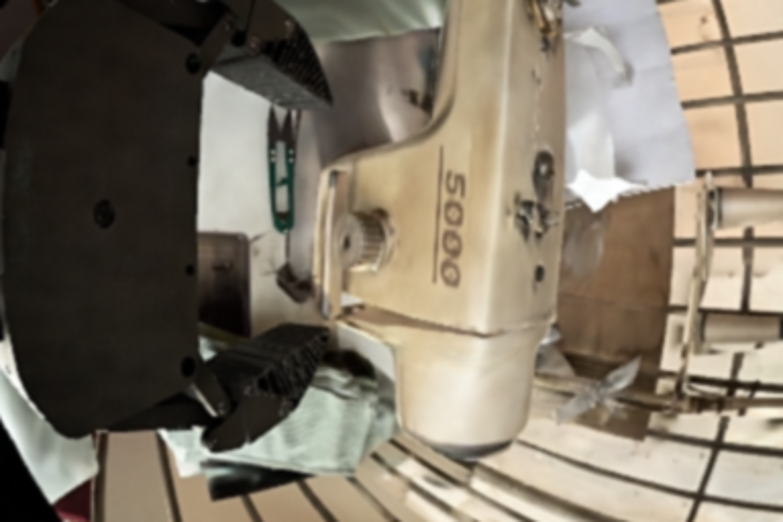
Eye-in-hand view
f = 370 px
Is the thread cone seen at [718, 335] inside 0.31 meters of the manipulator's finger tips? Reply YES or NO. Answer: NO
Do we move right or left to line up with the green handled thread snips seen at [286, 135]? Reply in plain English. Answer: For the green handled thread snips, it's left.
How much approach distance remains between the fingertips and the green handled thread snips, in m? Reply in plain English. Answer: Estimated 0.13 meters.
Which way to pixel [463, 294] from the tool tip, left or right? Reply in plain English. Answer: Hmm, right.
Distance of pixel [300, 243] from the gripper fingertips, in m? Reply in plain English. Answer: Around 0.18 meters, I'd say.
